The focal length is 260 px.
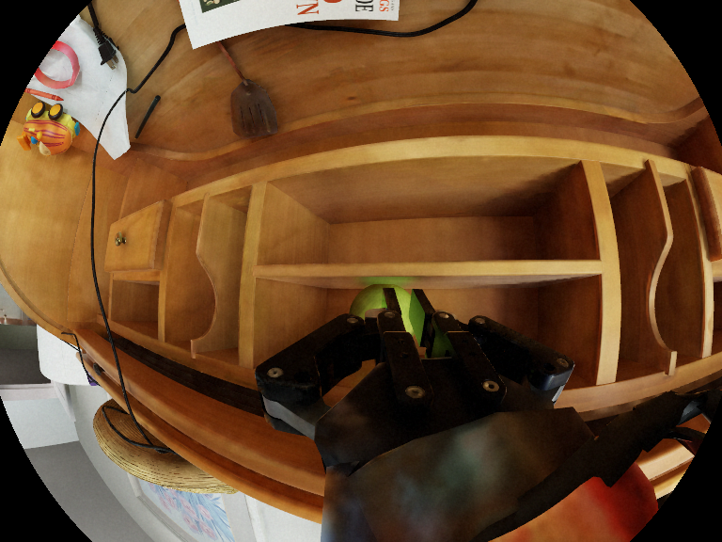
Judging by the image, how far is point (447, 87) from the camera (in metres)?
0.258

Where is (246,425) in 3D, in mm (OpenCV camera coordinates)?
(-78, 106, 147)

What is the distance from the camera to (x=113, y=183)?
36.1cm

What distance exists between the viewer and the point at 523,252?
0.855ft

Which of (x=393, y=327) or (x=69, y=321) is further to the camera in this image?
(x=69, y=321)

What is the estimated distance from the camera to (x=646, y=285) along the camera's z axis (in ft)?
0.414

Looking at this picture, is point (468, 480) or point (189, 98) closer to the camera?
point (468, 480)

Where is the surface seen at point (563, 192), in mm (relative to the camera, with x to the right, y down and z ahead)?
(173, -67, 171)

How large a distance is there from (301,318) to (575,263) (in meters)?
0.248

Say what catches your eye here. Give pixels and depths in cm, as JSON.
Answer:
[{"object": "spatula", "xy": [251, 95], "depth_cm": 26.2}]

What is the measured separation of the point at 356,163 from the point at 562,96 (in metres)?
0.307

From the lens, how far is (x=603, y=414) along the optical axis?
0.419 ft

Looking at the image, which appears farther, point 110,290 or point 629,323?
point 110,290

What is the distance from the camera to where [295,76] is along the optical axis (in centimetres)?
24.9

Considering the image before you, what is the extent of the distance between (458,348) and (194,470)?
0.944 ft

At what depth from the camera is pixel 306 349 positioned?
0.096 m

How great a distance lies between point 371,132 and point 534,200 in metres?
0.237

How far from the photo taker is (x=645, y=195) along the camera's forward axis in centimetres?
11.8
